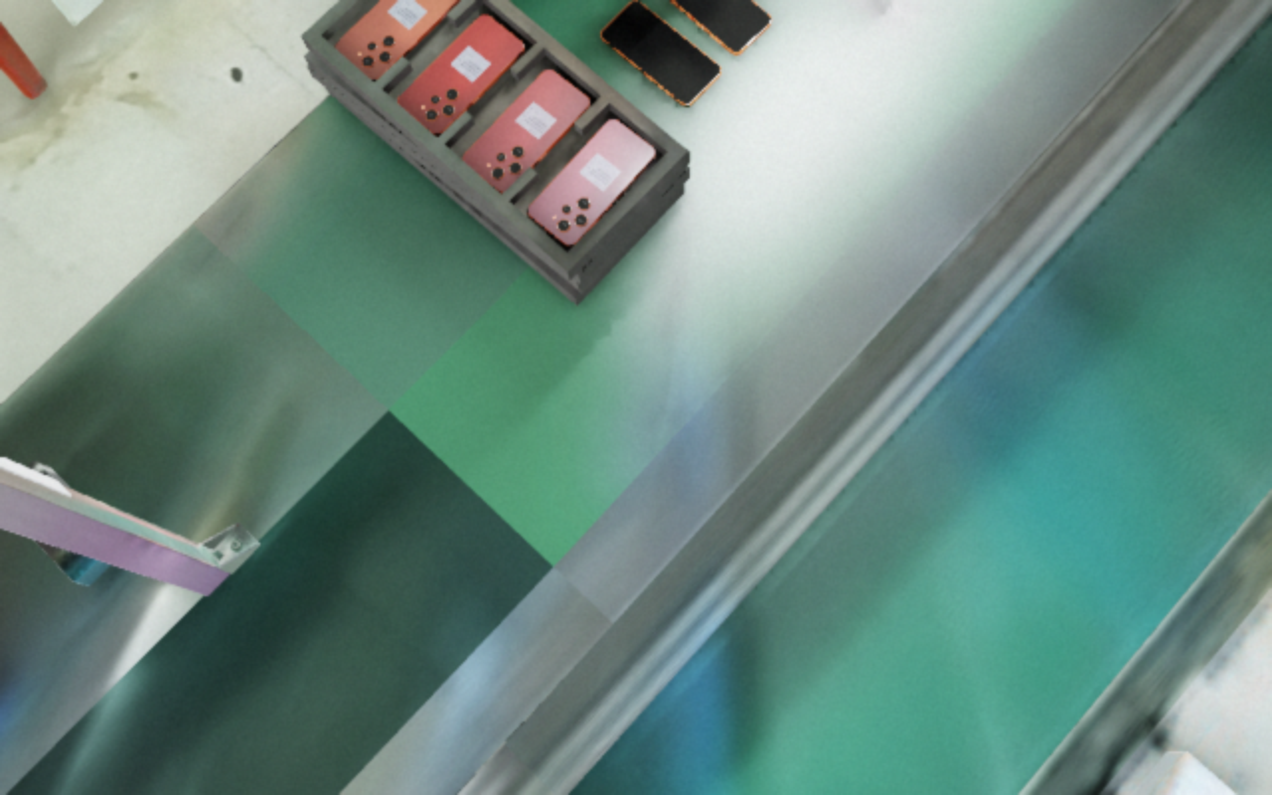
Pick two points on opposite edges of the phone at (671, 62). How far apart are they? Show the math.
True size ≈ 16.9 cm
Edge pixels: (616, 17), (705, 89)
Apparent size = sqrt((705 - 616)^2 + (89 - 17)^2) = 114 px
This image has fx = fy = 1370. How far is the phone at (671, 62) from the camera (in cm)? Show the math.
Distance = focal length * true size / apparent size = 1370 * 16.9 / 114 = 203.1 cm
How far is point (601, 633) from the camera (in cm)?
173.5
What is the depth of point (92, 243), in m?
2.695
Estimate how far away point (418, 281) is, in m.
1.866
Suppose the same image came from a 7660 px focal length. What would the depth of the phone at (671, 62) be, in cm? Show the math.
Distance = focal length * true size / apparent size = 7660 * 16.9 / 114 = 1135.6 cm
